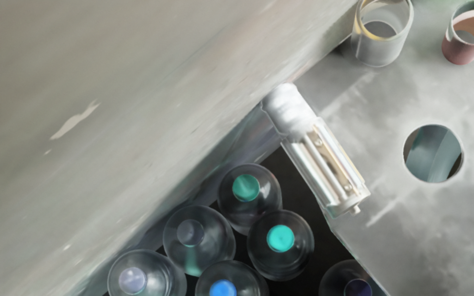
The distance from the camera to the grey tube at 365,49 comes out to 108.8 centimeters.
The distance from the camera to the dark bottle at 283,259 comes out to 123.4 centimeters.
Width-wise, the dark bottle at 283,259 comes in at 7.8 centimeters.
